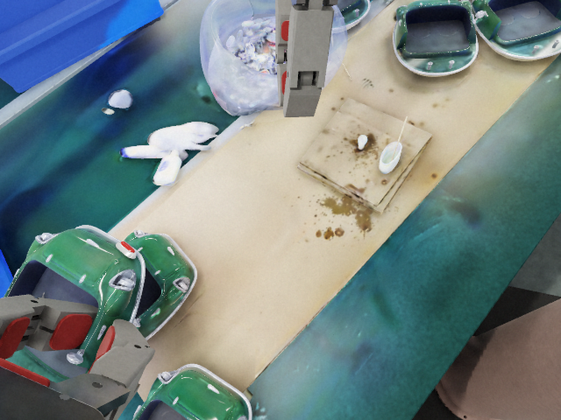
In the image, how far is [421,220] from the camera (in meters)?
0.527

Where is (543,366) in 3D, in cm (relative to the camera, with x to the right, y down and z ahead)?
(30.7, 18.3, 42.2)

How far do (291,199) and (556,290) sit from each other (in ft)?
3.455

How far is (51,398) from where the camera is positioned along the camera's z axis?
0.177 metres

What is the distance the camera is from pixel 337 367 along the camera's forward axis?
45.4 cm

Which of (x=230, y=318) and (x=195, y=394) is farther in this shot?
(x=230, y=318)

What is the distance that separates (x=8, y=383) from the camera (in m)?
0.175

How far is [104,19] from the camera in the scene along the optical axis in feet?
2.587

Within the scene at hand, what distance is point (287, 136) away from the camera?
2.068 ft

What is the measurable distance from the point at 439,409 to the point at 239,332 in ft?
2.038

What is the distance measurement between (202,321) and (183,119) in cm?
39.6

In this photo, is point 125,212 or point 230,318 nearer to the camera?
point 230,318

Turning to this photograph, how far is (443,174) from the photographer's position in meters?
0.551

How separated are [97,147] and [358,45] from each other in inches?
21.55

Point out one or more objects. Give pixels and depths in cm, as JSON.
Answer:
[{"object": "white glue dish", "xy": [388, 152], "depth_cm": 55.9}, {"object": "white gloves", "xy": [179, 136], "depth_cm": 65.3}, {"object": "white bottle", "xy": [160, 178], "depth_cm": 61.7}]

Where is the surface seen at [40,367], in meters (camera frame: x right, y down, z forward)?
(-0.238, 0.157, 0.357)

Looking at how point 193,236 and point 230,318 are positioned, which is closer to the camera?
point 230,318

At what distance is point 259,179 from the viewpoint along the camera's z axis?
597mm
